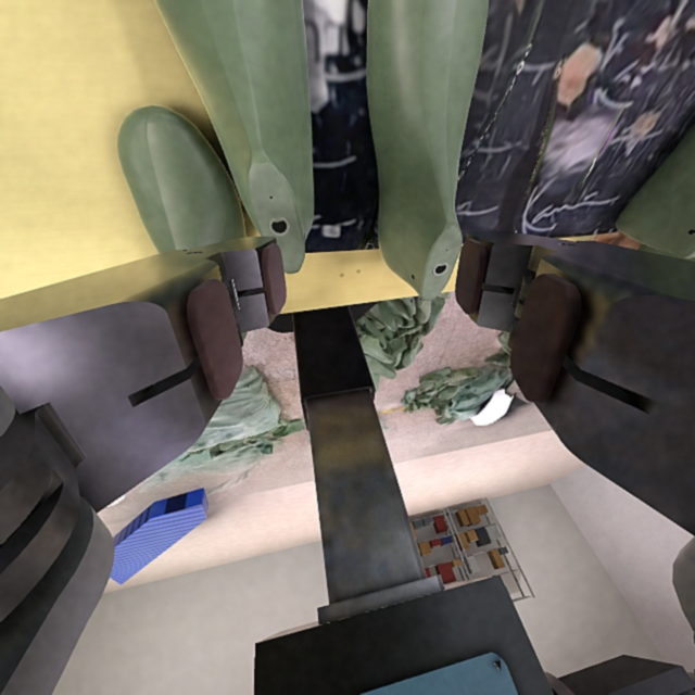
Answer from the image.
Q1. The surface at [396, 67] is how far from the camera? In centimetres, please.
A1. 18.5 centimetres, roughly.

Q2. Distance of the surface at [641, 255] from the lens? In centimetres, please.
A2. Roughly 6.8 centimetres from the viewpoint.

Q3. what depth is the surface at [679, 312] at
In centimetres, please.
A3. Its depth is about 4.1 centimetres.

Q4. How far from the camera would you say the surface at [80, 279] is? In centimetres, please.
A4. Estimated at 6.2 centimetres.

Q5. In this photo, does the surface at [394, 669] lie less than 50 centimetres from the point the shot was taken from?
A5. yes

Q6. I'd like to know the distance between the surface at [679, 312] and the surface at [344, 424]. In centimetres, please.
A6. approx 45.8 centimetres

